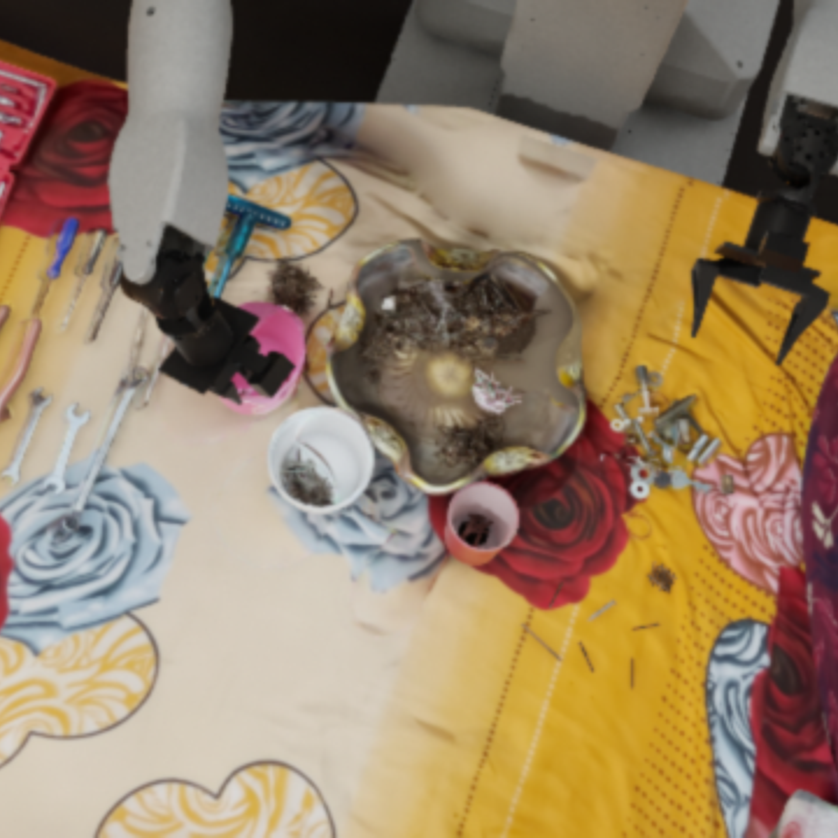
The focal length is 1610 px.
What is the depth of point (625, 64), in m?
1.94
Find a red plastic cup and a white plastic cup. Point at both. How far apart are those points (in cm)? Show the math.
Red plastic cup: at (464, 503), depth ≈ 177.3 cm
White plastic cup: at (334, 443), depth ≈ 183.1 cm
Gap in the image plane ≈ 15.7 cm
Depth gap = 183.1 - 177.3 = 5.8 cm
Straight-line distance = √(gap in the image plane² + depth gap²) = √(15.7² + 5.8²) = 16.7 cm
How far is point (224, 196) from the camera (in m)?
1.63
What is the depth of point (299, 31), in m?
2.59
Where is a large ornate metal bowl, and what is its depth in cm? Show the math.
Pixel: (448, 382)
Edges: (326, 376), (581, 350)
Span in pixels = √((581 - 326)² + (376 - 350)²) = 256 px
True span ≈ 29.6 cm
Distance = focal length × true span / span in pixels = 1610 × 29.6 / 256 = 186.2 cm
